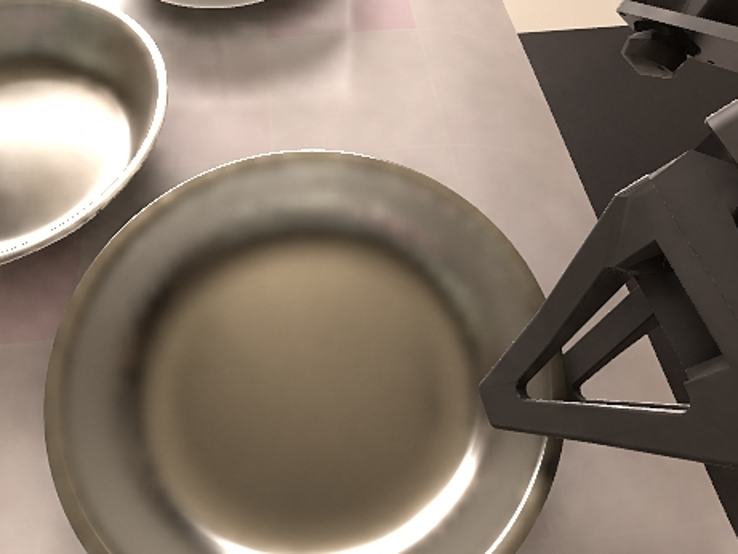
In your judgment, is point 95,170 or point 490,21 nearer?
point 95,170

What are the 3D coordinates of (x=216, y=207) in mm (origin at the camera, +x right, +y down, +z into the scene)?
(-70, -32, 221)

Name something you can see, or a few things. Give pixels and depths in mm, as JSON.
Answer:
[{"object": "steel dish", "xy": [272, 468], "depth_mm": 189}]

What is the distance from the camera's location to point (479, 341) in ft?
0.696

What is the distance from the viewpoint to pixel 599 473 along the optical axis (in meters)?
0.209

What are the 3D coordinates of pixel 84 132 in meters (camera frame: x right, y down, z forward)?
(-0.160, -0.081, 0.261)

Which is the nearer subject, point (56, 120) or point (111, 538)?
point (111, 538)

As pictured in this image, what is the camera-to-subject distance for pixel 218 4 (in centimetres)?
29.2

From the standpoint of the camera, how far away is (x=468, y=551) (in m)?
0.158

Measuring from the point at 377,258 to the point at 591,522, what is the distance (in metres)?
0.135

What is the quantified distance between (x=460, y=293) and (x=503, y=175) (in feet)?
0.293

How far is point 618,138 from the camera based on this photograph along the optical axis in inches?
22.65

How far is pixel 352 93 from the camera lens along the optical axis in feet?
0.952

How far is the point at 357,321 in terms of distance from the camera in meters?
0.219

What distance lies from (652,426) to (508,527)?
6.1 centimetres

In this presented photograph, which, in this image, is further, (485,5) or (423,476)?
(485,5)

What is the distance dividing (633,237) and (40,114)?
11.77 inches

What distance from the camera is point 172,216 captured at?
210mm
